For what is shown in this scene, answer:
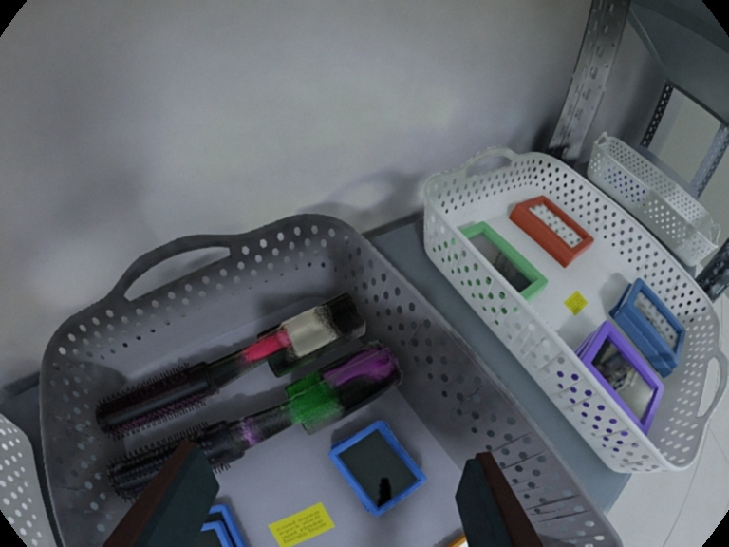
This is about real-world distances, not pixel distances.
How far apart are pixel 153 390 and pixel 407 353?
7.28 inches

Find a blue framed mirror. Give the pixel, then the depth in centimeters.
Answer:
(656, 317), 21.9 centimeters

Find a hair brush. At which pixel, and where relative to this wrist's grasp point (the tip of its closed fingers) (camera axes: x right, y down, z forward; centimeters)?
(181, 393), offset (-11.6, 2.6, 8.8)

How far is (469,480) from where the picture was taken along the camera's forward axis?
0.205 feet

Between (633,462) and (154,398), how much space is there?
0.343 m

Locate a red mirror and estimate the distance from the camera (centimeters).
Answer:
(539, 241), 31.9 centimeters

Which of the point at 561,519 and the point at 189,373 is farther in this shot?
the point at 189,373

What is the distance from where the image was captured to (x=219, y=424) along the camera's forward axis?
0.515 ft

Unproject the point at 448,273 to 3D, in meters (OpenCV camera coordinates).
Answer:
(0.074, 0.000, 0.258)

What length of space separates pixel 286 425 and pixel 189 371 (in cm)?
7.8

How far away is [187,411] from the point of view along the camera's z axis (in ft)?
0.582

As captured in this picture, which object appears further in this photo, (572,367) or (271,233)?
(271,233)

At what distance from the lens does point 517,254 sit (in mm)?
273

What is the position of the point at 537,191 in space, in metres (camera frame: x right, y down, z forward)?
(0.247, -0.117, 0.366)

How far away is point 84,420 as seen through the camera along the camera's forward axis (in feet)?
0.429

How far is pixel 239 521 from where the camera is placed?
0.446 feet

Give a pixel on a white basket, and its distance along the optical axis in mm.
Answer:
(600, 271), 302 mm

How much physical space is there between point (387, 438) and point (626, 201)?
593 millimetres

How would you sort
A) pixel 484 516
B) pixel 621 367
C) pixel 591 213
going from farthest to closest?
pixel 591 213 → pixel 621 367 → pixel 484 516

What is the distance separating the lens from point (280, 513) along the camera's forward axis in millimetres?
144

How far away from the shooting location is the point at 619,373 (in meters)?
0.181
